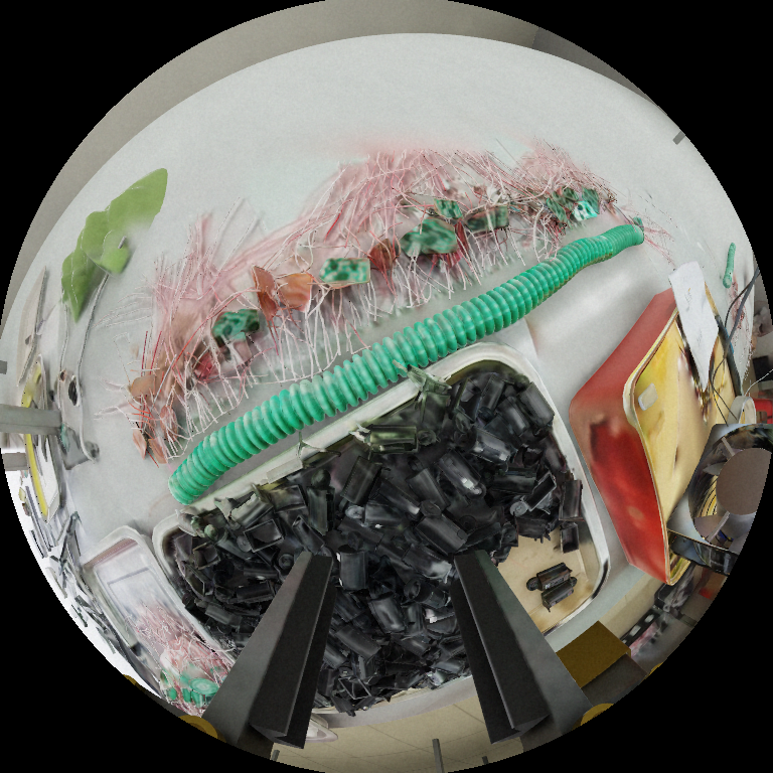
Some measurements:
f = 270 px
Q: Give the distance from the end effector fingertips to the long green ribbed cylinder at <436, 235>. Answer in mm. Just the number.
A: 194
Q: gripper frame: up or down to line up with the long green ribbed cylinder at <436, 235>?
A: up
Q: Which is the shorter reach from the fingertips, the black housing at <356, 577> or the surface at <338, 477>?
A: black housing at <356, 577>
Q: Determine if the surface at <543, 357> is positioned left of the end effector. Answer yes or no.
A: no
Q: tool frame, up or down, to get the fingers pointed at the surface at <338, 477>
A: up
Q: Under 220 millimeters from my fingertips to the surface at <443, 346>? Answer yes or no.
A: yes
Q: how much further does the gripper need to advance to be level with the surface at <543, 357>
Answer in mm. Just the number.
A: 102
